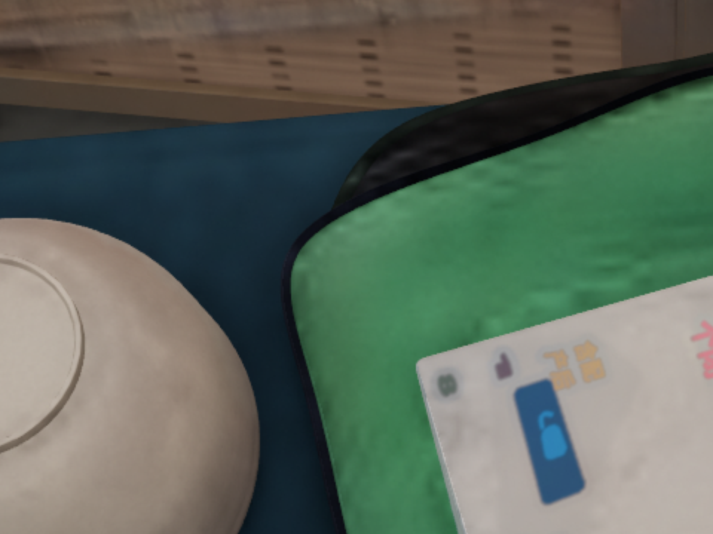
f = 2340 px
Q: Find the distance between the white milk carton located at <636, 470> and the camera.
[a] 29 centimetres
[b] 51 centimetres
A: b
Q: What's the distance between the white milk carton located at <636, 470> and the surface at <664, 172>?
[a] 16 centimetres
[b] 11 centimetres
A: b
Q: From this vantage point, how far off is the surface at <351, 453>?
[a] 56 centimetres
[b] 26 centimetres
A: a
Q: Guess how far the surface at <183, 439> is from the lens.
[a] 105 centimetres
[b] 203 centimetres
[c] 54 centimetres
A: c
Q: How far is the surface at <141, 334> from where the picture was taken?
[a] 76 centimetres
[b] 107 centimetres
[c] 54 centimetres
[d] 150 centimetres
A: c
